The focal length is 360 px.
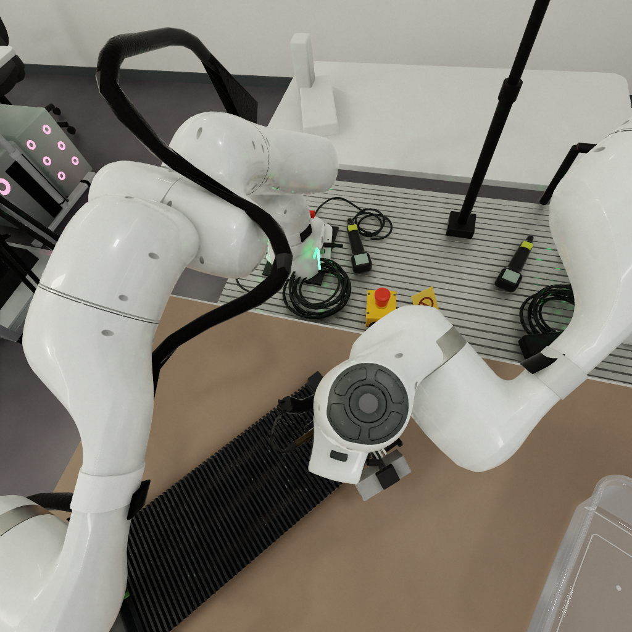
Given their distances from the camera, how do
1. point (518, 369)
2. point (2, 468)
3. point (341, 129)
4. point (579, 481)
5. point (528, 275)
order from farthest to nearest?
point (2, 468) → point (341, 129) → point (528, 275) → point (518, 369) → point (579, 481)

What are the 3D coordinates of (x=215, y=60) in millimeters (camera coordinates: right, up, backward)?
(-162, 412, -573)

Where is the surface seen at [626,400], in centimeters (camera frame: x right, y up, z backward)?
(55.2, -15.0, -63.2)

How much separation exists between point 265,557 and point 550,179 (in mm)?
1212

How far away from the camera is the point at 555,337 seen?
0.792m

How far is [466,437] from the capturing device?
13.00 inches

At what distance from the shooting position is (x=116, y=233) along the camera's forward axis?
317 millimetres

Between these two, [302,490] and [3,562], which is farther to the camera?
[302,490]

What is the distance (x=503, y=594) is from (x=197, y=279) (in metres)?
1.856

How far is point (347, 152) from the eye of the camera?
3.949 feet

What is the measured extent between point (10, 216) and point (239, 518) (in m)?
0.907

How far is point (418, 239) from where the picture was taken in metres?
1.003

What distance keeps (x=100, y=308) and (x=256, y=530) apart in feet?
1.511

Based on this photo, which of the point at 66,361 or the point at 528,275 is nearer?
the point at 66,361

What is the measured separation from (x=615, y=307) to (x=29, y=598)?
531mm

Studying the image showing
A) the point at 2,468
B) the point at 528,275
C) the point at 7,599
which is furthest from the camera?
the point at 2,468

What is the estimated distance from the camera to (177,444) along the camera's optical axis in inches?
26.72

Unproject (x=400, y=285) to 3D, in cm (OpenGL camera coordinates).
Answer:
(22.4, 8.1, -93.9)

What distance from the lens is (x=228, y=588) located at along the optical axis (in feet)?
1.848

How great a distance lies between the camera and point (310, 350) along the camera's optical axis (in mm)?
740

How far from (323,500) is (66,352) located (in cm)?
47.4

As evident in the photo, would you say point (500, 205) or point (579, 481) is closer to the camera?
point (579, 481)

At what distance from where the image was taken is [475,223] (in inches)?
39.71
